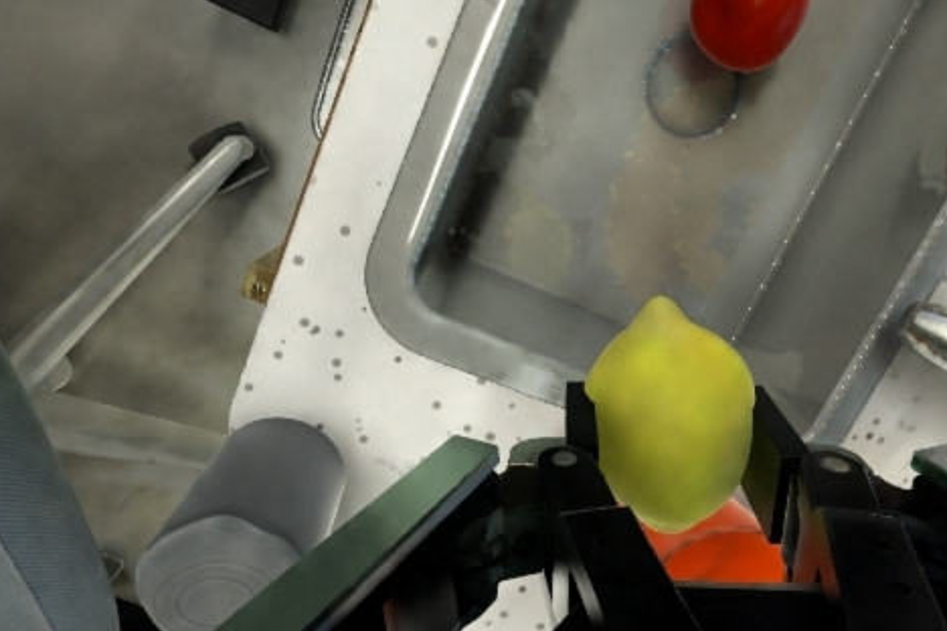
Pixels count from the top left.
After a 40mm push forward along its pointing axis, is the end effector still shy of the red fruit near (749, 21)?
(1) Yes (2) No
(1) Yes
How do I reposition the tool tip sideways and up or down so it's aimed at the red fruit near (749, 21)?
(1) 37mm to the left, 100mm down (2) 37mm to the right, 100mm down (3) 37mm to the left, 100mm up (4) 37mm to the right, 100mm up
(4) 37mm to the right, 100mm up
